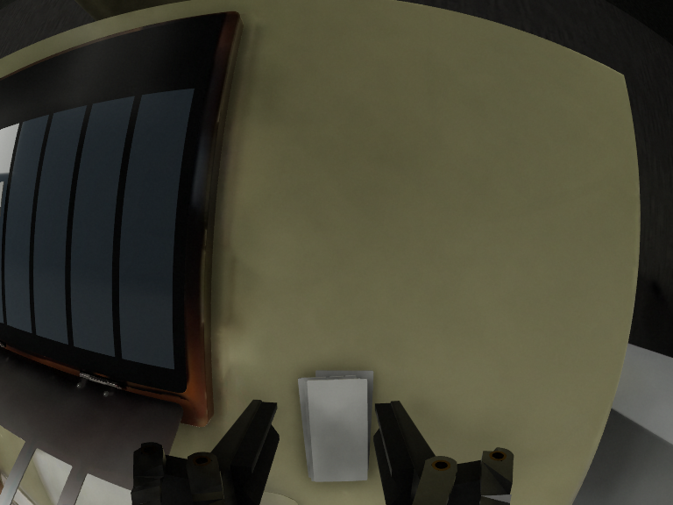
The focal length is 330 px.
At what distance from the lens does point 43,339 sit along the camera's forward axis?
174 millimetres

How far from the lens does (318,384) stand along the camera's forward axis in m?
0.18

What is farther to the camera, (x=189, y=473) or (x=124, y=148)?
(x=124, y=148)

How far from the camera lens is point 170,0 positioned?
0.37 meters

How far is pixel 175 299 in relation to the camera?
6.87 inches

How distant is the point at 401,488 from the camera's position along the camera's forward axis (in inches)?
3.59

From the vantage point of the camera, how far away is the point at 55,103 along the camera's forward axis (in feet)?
0.58

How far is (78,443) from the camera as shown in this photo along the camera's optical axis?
0.424 ft

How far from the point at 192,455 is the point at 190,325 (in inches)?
3.90

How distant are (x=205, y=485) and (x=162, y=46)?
0.25 m

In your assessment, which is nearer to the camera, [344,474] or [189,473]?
[189,473]

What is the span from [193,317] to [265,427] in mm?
83

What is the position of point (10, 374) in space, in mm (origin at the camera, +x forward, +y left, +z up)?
(151, 248, -93)

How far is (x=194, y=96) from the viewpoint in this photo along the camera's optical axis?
17.5 cm

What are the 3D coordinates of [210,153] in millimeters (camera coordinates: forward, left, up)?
(175, 72, 57)

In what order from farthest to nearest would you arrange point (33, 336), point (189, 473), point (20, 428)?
point (33, 336)
point (20, 428)
point (189, 473)

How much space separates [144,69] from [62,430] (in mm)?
241

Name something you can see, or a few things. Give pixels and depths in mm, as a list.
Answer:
- hinged fixture [89,434]: 136 mm
- blue-grey rectangular strip [65,123]: 174 mm
- white card [303,408]: 182 mm
